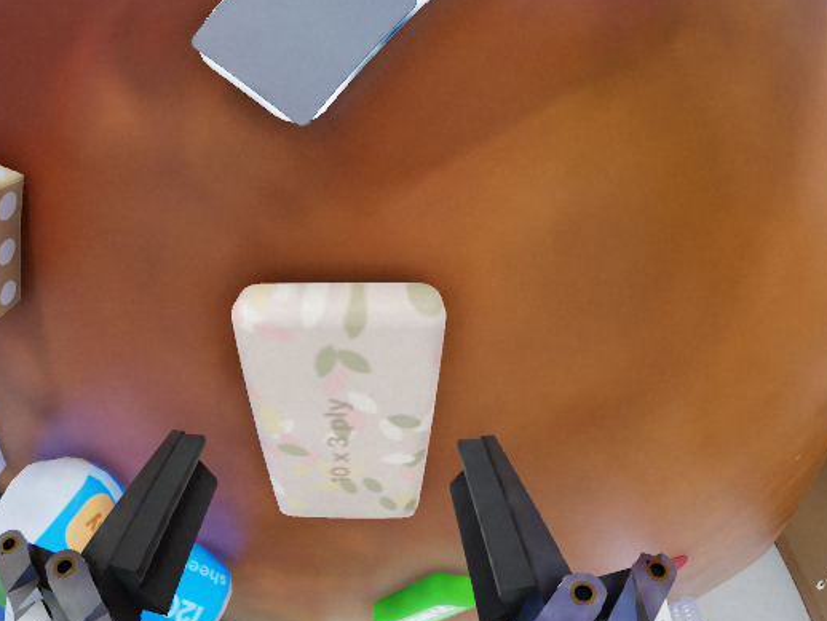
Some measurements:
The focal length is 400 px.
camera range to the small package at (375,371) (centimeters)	11
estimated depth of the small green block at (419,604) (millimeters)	221
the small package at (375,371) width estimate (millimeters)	59
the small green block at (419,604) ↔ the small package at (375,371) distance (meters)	0.21
